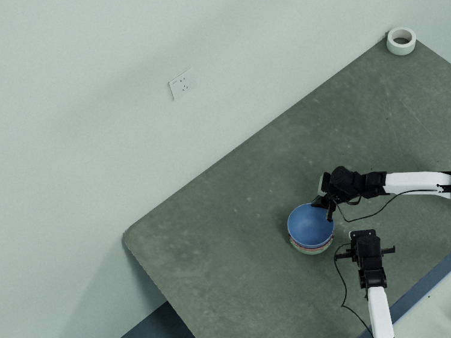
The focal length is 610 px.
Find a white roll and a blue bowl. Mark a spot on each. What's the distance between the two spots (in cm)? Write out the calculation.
White roll: at (394, 48), depth ≈ 236.9 cm
Blue bowl: at (303, 229), depth ≈ 197.8 cm
Difference in the image plane ≈ 75.8 cm
Depth difference = 236.9 − 197.8 = 39.1 cm
Total distance = √(difference in the image plane² + depth difference²) = √(75.8² + 39.1²) = 85.3 cm
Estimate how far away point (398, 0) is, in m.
2.327
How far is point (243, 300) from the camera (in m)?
1.931
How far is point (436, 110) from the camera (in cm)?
223.3
